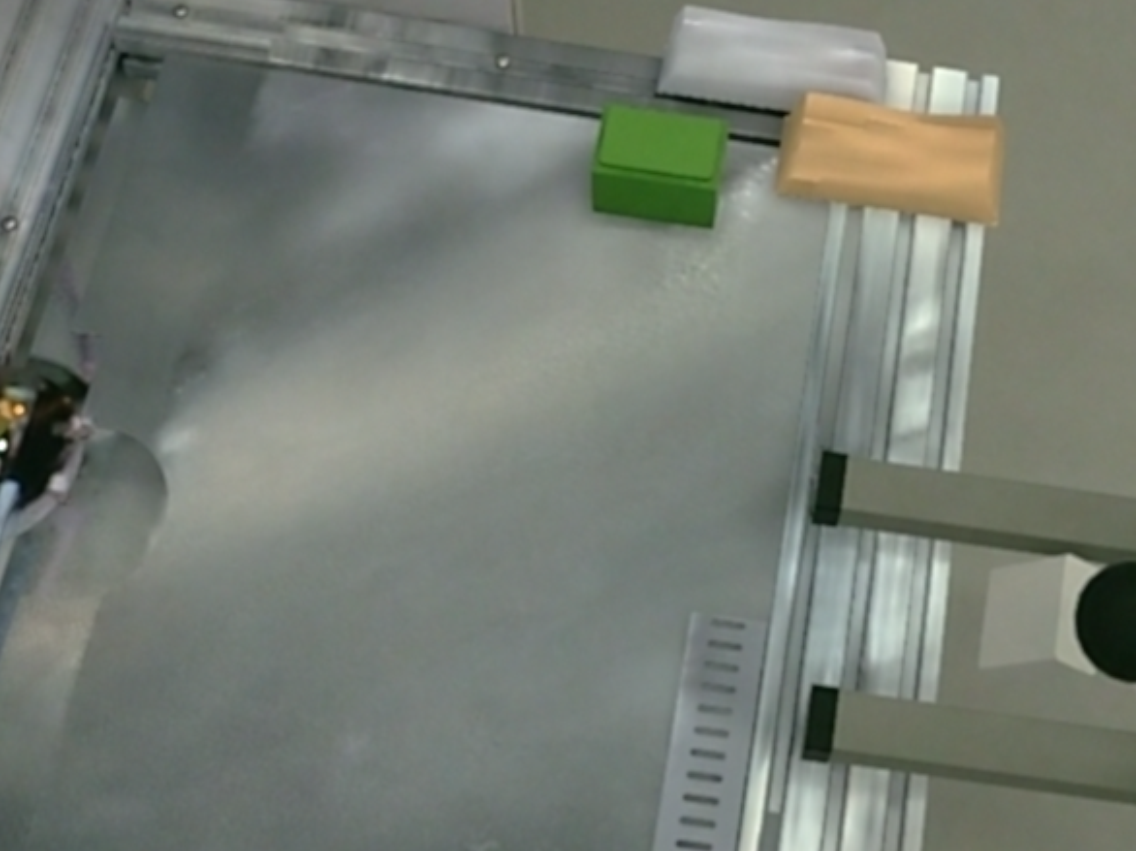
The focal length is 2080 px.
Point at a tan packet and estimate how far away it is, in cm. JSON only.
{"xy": [896, 159], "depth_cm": 118.2}
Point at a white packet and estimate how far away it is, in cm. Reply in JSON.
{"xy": [764, 59], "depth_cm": 120.0}
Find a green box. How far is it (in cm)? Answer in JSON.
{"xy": [693, 154], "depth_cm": 114.5}
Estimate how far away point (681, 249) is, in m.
1.175
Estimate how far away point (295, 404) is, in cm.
110.8
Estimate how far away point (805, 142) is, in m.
1.180
